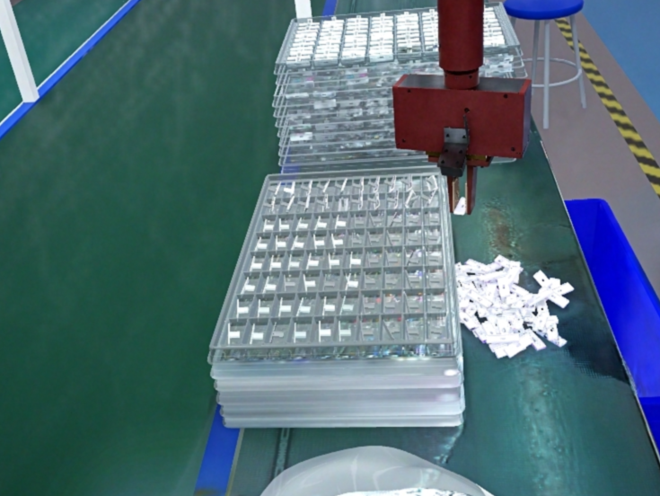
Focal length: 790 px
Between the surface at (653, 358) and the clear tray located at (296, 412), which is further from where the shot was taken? surface at (653, 358)
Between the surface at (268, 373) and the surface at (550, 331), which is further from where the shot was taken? surface at (550, 331)
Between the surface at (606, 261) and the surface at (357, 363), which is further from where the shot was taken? surface at (606, 261)
